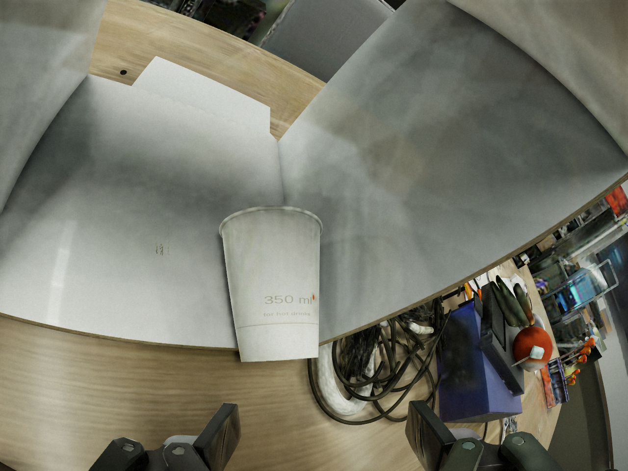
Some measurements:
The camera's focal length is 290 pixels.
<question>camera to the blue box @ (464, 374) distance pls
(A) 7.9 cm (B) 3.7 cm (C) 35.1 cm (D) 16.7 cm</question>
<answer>C</answer>
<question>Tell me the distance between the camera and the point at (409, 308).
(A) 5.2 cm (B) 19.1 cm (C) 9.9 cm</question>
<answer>B</answer>
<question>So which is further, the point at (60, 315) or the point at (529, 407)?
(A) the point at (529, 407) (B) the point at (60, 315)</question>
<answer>A</answer>
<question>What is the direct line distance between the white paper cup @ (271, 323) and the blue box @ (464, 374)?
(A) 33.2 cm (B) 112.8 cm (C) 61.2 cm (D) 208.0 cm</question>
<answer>A</answer>
